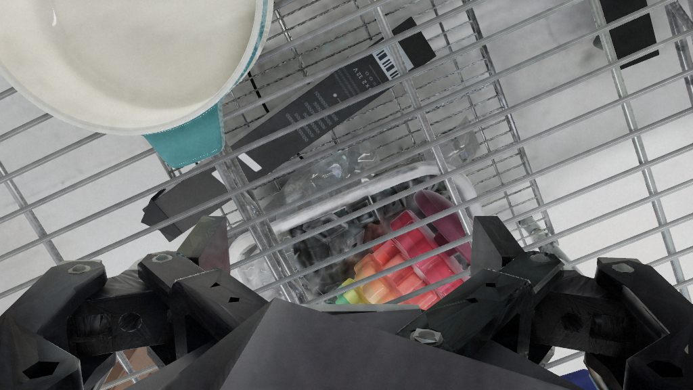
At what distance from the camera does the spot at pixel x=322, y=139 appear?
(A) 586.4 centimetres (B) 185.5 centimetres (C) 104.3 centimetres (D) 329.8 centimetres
C
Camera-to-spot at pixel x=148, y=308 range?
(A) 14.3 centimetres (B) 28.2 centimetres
A
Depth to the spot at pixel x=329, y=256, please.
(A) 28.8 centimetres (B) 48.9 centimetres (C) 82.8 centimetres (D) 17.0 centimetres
C
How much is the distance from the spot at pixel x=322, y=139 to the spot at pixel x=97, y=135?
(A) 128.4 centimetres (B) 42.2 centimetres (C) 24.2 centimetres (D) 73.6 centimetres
D
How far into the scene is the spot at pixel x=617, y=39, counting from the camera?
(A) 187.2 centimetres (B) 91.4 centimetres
B
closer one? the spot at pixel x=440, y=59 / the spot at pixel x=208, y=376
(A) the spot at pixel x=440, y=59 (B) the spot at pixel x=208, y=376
B
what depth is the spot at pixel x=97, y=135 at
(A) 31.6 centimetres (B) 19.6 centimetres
A
